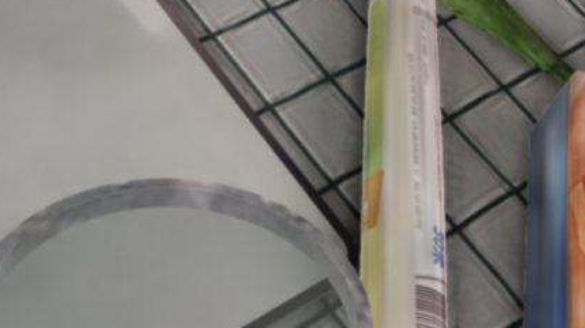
Looking at this photo, what's the depth of the spot at (557, 16)?
I'd estimate 548mm.
Estimate the true distance between the spot at (557, 16) and the spot at (217, 10).
I get 184mm.
How far from the camera would you say the spot at (209, 26) is?
It's about 490mm away.
What's the range from the camera to the spot at (217, 10)?
Looks like 496mm.
For the log: distance between the spot at (209, 26) and the spot at (24, 186)?
That's roughly 126mm.
Estimate the distance between the camera and the spot at (24, 186).
416mm, roughly.
